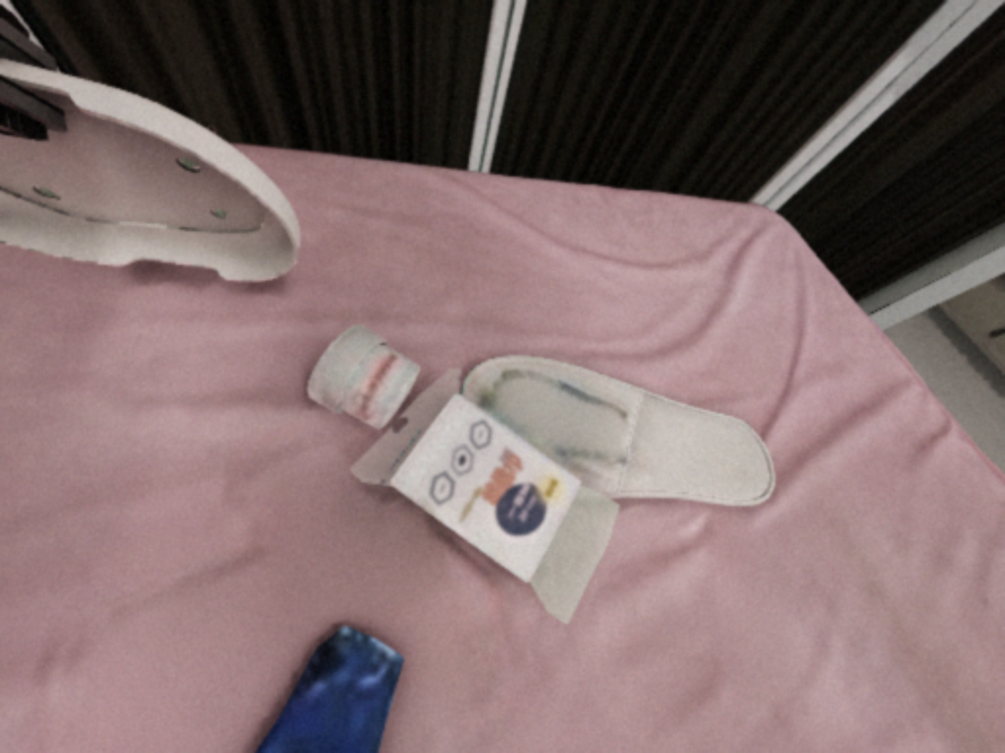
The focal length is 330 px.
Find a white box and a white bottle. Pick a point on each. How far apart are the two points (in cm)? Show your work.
White box: at (428, 450), depth ≈ 21.2 cm
White bottle: at (383, 369), depth ≈ 19.5 cm
Difference in the image plane ≈ 5.6 cm
Depth difference = 21.2 - 19.5 = 1.7 cm
Total distance = √(difference in the image plane² + depth difference²) = √(5.6² + 1.7²) = 5.9 cm
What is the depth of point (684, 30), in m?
0.561
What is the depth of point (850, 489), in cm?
30.8
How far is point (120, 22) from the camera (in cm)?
37.2
